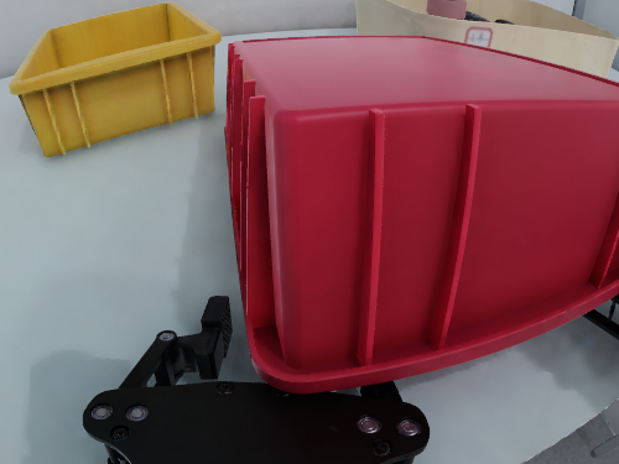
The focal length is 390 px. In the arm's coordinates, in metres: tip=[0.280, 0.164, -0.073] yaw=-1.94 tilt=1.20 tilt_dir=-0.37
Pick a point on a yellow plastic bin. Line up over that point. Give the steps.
Yellow plastic bin: at (124, 63)
Where the gripper would land: (272, 340)
Error right in the picture ≈ -0.120 m
Error up in the picture ≈ 0.175 m
Picture right, in the arm's axes = (cos(yaw), sin(yaw)) = (cos(-1.94), sin(-1.94)) = (-0.361, -0.933)
Picture up, in the arm's axes = (-sin(yaw), cos(yaw)) = (0.933, -0.361)
Move = error right × picture right + error up × picture up = -0.120 × (-0.361, -0.933) + 0.175 × (0.933, -0.361) = (0.207, 0.049) m
Target = tip + move = (0.280, 0.164) + (0.207, 0.049) = (0.487, 0.213) m
Length of the move = √(0.207² + 0.049²) = 0.213 m
Lined up before the move (within 0.02 m)? 0.213 ≥ 0.02, so no
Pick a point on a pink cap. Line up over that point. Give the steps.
Pink cap: at (448, 6)
Where the gripper would land: (272, 340)
Error right in the picture ≈ 0.183 m
Error up in the picture ≈ 0.359 m
Picture right, in the arm's axes = (cos(yaw), sin(yaw)) = (cos(-1.94), sin(-1.94)) = (-0.361, -0.933)
Picture up, in the arm's axes = (-sin(yaw), cos(yaw)) = (0.933, -0.361)
Move = error right × picture right + error up × picture up = 0.183 × (-0.361, -0.933) + 0.359 × (0.933, -0.361) = (0.269, -0.300) m
Target = tip + move = (0.280, 0.164) + (0.269, -0.300) = (0.549, -0.136) m
Length of the move = √(0.269² + (-0.300)²) = 0.403 m
Lined up before the move (within 0.02 m)? 0.403 ≥ 0.02, so no
